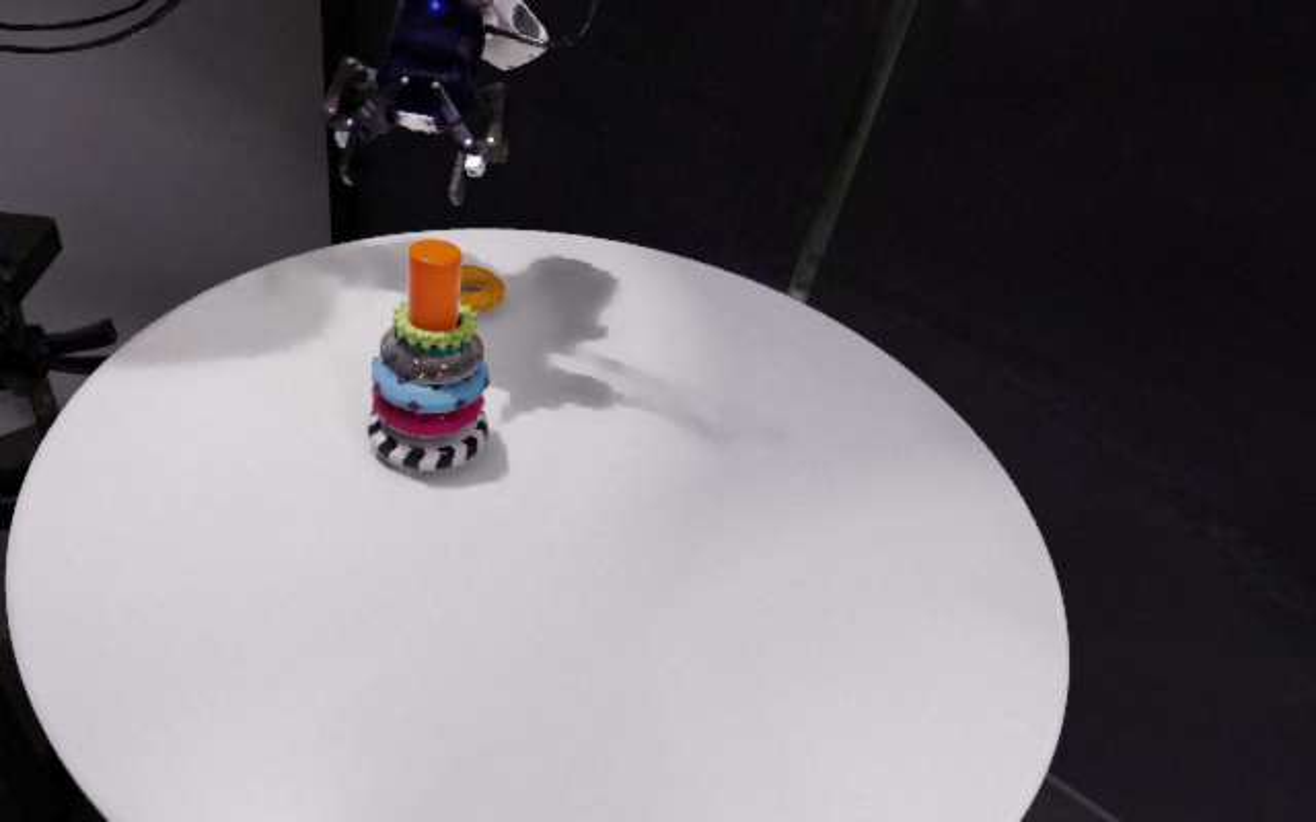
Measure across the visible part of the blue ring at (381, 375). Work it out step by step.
Physical size ≈ 9.1 cm
Edges: (372, 381), (485, 388)
Size in pixels = √((485 − 372)² + (388 − 381)²) = 113 px
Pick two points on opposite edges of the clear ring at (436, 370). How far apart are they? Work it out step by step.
Physical size ≈ 7.9 cm
Edges: (380, 353), (481, 362)
Size in pixels = √((481 − 380)² + (362 − 353)²) = 101 px
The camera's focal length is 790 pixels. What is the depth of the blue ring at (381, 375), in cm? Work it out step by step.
Depth = focal length × physical size / size in pixels = 790 × 9.1 / 113 = 63.6 cm
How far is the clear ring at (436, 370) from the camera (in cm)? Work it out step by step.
Depth = focal length × physical size / size in pixels = 790 × 7.9 / 101 = 61.8 cm
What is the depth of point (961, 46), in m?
1.33
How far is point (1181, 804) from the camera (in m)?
1.65
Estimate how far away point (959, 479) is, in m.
0.84
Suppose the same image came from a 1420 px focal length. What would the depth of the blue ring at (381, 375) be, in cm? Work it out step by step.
Depth = focal length × physical size / size in pixels = 1420 × 9.1 / 113 = 114.4 cm
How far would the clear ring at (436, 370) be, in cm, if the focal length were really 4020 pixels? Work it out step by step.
Depth = focal length × physical size / size in pixels = 4020 × 7.9 / 101 = 314.4 cm
